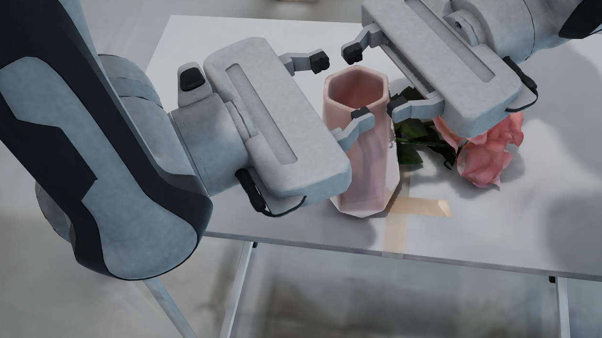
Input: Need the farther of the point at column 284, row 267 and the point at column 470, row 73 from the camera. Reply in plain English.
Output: The point at column 284, row 267 is more distant.
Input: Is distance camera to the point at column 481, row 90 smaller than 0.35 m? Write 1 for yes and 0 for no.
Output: 0
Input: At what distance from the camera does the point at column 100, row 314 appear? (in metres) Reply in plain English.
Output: Close to 1.511 m.
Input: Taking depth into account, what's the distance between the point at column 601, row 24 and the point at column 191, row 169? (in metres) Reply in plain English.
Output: About 0.403 m, straight-line.
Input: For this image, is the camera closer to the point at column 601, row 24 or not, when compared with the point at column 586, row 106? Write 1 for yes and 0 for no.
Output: 1
